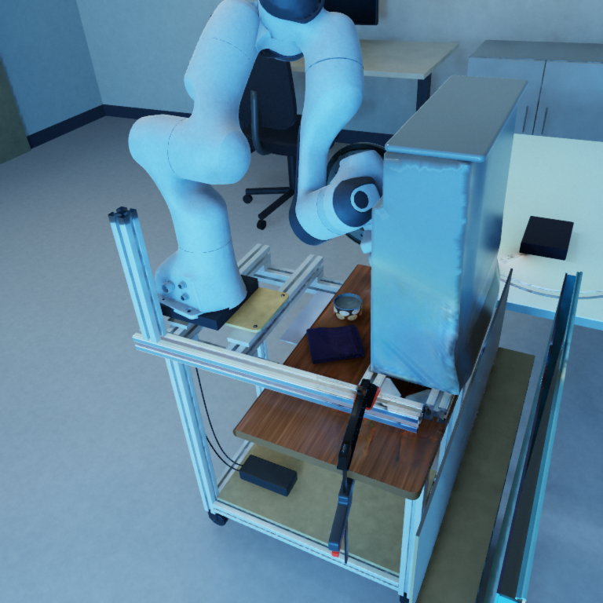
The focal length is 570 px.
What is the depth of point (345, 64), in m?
1.02
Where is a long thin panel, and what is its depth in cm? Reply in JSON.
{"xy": [571, 283], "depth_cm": 106.4}
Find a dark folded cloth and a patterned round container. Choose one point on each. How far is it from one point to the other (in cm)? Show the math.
Dark folded cloth: pixel (340, 337), depth ≈ 120.9 cm
Patterned round container: pixel (345, 303), depth ≈ 128.0 cm
Difference in the image plane ≈ 7.4 cm
Depth difference = 128.0 - 120.9 = 7.1 cm
Distance = √(difference in the image plane² + depth difference²) = √(7.4² + 7.1²) = 10.3 cm
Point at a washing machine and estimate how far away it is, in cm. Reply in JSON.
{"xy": [451, 198], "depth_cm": 79.6}
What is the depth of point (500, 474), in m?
0.96
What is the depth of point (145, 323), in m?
1.18
